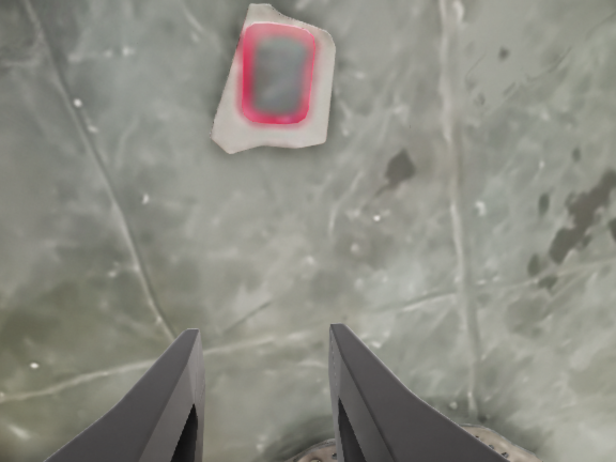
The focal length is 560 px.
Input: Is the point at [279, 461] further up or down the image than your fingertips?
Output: Down.
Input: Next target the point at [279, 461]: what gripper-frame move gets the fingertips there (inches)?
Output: Right 0.1 in, down 5.5 in, forward 3.2 in.
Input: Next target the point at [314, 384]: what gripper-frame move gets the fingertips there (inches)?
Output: Right 0.7 in, down 3.7 in, forward 3.2 in.
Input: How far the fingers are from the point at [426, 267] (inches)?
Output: 4.3 in.
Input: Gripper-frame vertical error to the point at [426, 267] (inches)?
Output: Down 1.5 in.
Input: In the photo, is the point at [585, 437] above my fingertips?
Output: No.
